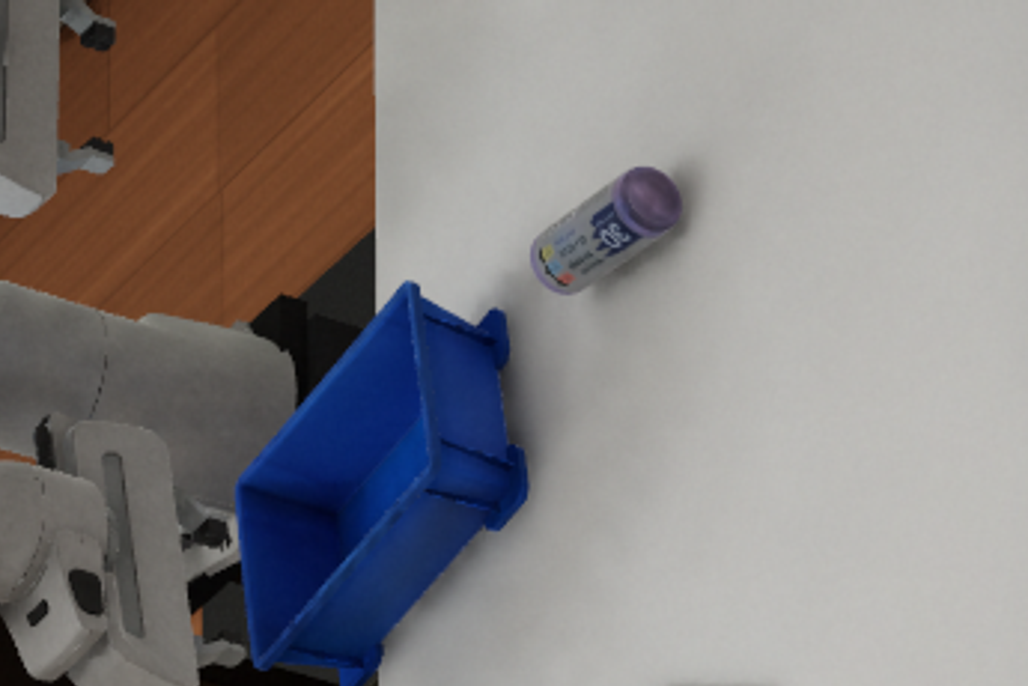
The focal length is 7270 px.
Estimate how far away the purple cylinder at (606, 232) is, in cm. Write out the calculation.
True size ~ 4.6 cm
Edges: (584, 200), (625, 259)
Size in the image = sqrt((625 - 584)**2 + (259 - 200)**2) = 72 px
Depth = focal length * true size / size in the image = 7270 * 4.6 / 72 = 464.5 cm
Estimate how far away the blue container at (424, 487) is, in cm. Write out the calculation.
True size ~ 26.9 cm
Edges: (250, 644), (509, 339)
Size in the image = sqrt((509 - 250)**2 + (644 - 339)**2) = 400 px
Depth = focal length * true size / size in the image = 7270 * 26.9 / 400 = 488.9 cm
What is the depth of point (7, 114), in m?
4.60
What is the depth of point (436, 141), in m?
4.95
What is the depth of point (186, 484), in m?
4.97
